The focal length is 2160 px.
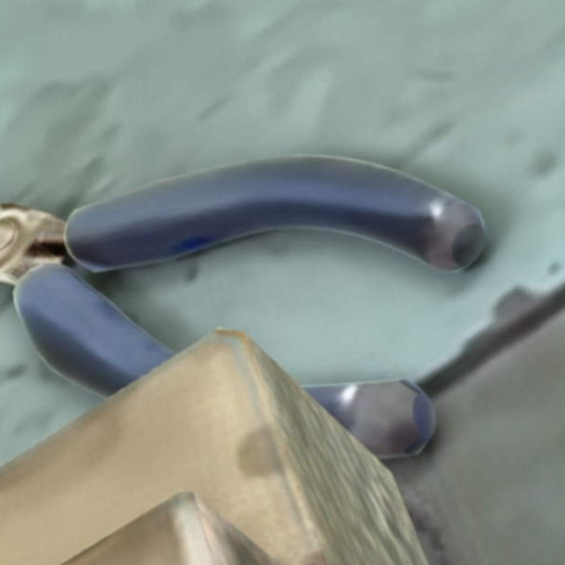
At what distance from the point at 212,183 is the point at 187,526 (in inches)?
8.75

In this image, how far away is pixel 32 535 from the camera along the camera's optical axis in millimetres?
295

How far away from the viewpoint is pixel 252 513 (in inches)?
10.88

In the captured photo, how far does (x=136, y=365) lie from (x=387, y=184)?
5.9cm

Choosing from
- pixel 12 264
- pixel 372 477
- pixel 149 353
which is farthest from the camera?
pixel 12 264

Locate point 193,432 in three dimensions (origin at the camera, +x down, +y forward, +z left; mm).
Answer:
(20, 289, 12)

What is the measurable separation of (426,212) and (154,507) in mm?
188

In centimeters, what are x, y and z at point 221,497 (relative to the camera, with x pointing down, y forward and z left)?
(2.8, 28.1, 0.8)

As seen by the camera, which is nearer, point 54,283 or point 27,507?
point 27,507

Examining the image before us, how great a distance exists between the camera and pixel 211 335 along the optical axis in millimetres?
297

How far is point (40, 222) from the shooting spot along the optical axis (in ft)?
1.47

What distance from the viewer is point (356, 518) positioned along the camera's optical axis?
0.970 feet

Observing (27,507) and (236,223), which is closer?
(27,507)

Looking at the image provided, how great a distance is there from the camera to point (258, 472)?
0.917 ft

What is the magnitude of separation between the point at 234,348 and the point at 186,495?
0.09 metres

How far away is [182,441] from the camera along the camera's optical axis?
0.29 metres

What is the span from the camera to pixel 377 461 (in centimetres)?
32.5
